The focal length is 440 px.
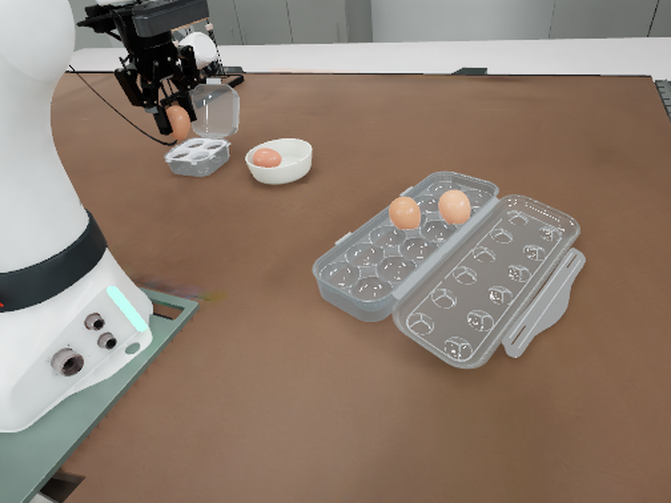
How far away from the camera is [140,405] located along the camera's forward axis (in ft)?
1.413

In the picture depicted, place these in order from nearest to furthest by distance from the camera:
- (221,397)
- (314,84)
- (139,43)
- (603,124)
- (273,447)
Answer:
(273,447) → (221,397) → (139,43) → (603,124) → (314,84)

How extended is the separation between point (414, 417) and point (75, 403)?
33.0cm

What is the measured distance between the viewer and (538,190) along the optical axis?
0.659m

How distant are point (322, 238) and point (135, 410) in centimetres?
31.6

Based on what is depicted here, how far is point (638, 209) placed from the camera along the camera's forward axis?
0.597 meters

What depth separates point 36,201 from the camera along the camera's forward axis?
37.6 cm

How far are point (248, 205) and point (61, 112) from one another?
896mm

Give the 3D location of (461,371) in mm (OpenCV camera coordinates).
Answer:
(121, 116, 422)

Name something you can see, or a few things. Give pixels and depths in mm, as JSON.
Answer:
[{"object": "white bowl", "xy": [292, 149], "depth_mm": 827}, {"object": "brown egg", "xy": [181, 115], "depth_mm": 731}]

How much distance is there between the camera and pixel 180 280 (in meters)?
0.581

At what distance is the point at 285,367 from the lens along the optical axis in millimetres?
448

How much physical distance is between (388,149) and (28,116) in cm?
60.3

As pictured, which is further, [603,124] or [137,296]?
[603,124]

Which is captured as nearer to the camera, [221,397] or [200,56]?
[221,397]

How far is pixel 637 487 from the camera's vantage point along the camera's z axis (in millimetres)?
327

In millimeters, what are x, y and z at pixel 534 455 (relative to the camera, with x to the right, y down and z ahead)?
(160, 165, 353)

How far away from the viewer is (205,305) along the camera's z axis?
53.6 cm
